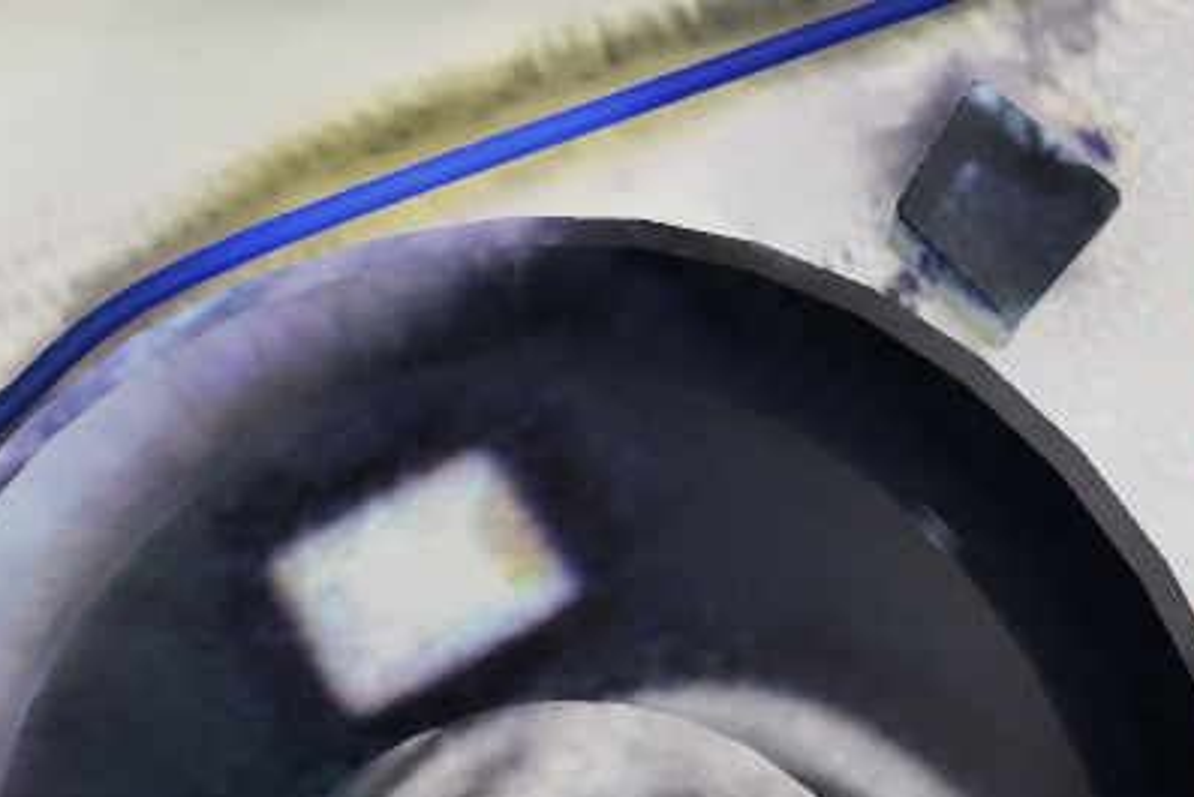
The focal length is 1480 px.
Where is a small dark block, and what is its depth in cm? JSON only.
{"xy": [1003, 263], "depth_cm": 20.8}
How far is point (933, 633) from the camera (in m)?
0.086
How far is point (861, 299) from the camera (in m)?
0.085
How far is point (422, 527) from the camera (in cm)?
8.8
